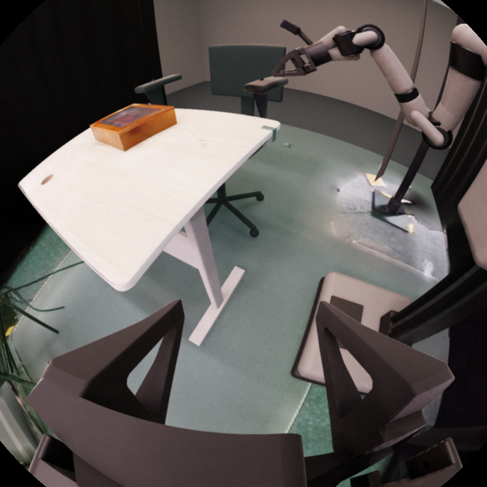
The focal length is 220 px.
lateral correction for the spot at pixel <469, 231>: 414 mm to the right
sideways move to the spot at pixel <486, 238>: 396 mm to the right
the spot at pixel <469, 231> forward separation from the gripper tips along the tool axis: 157 mm
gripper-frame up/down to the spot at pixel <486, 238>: 6 mm up
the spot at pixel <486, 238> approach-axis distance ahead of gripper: 103 mm
